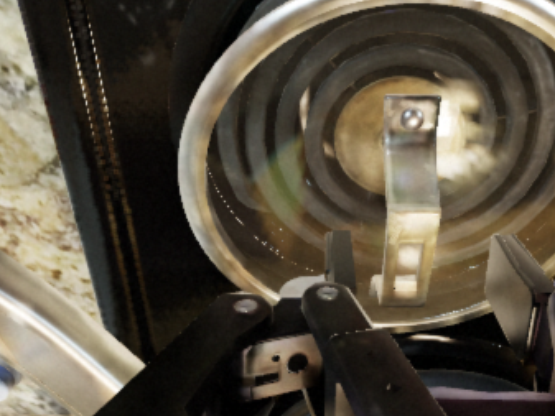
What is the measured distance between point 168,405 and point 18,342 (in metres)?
0.068

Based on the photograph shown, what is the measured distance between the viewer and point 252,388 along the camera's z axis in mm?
119

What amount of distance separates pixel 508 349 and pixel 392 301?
0.124 meters

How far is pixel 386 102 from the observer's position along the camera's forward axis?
177mm

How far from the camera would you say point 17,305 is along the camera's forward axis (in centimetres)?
12.9

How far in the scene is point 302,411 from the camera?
0.304 m

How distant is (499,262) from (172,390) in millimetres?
102

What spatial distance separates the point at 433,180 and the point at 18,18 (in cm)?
21.3

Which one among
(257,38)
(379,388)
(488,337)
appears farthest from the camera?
(488,337)

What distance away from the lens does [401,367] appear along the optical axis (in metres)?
0.089

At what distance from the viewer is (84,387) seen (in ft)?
0.467

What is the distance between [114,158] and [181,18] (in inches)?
2.73

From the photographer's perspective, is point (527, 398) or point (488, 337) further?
point (488, 337)

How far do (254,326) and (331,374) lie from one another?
2.0 centimetres

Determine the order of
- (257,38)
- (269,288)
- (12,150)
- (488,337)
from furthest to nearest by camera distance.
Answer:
(12,150), (488,337), (269,288), (257,38)

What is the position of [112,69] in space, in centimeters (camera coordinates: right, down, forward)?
(-6.4, -5.5, 21.6)

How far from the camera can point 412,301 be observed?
0.639 ft

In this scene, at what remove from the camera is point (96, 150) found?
0.230 m

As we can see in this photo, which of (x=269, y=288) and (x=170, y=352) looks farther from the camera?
(x=269, y=288)

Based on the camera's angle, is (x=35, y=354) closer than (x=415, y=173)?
Yes

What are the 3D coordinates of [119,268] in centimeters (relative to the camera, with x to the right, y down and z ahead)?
(-7.5, 2.9, 26.4)

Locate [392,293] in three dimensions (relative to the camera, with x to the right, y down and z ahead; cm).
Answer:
(4.2, 3.1, 19.2)

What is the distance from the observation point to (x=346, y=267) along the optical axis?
0.458ft
